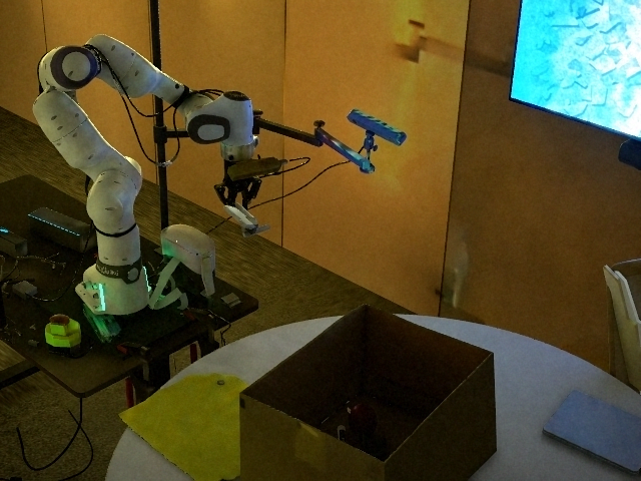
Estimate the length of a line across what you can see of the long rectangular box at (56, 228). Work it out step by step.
True size ≈ 8.8 cm
Edge pixels: (52, 240), (63, 214)
Size in the image = √((63 − 52)² + (240 − 214)²) = 28 px
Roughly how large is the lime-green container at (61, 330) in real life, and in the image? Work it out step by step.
True size ≈ 10.2 cm
Edge pixels: (63, 314), (63, 353)
Size in the image = 353 − 314 = 39 px
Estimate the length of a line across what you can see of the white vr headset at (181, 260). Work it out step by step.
True size ≈ 23.2 cm
Edge pixels: (181, 224), (181, 309)
Size in the image = 309 − 224 = 85 px
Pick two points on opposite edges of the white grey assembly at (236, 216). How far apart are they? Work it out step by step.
True size ≈ 12.0 cm
Edge pixels: (223, 207), (259, 232)
Size in the image = √((259 − 223)² + (232 − 207)²) = 44 px
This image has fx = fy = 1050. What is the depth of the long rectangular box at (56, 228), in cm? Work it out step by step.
Distance = focal length × true size ÷ size in the image = 1050 × 8.8 ÷ 28 = 330.0 cm
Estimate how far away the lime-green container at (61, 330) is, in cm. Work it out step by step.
Distance = focal length × true size ÷ size in the image = 1050 × 10.2 ÷ 39 = 274.6 cm
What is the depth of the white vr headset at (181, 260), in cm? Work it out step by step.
Distance = focal length × true size ÷ size in the image = 1050 × 23.2 ÷ 85 = 286.6 cm
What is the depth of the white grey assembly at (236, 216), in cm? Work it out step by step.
Distance = focal length × true size ÷ size in the image = 1050 × 12.0 ÷ 44 = 286.4 cm
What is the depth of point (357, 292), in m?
4.45
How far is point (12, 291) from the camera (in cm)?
298.3
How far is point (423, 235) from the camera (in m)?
4.14
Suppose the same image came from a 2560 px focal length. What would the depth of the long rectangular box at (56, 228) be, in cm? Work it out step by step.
Distance = focal length × true size ÷ size in the image = 2560 × 8.8 ÷ 28 = 804.6 cm
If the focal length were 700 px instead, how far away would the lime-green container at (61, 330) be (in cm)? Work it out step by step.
Distance = focal length × true size ÷ size in the image = 700 × 10.2 ÷ 39 = 183.1 cm
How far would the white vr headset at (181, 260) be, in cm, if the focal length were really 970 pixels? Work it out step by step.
Distance = focal length × true size ÷ size in the image = 970 × 23.2 ÷ 85 = 264.8 cm
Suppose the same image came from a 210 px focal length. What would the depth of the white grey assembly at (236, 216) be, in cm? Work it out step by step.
Distance = focal length × true size ÷ size in the image = 210 × 12.0 ÷ 44 = 57.3 cm
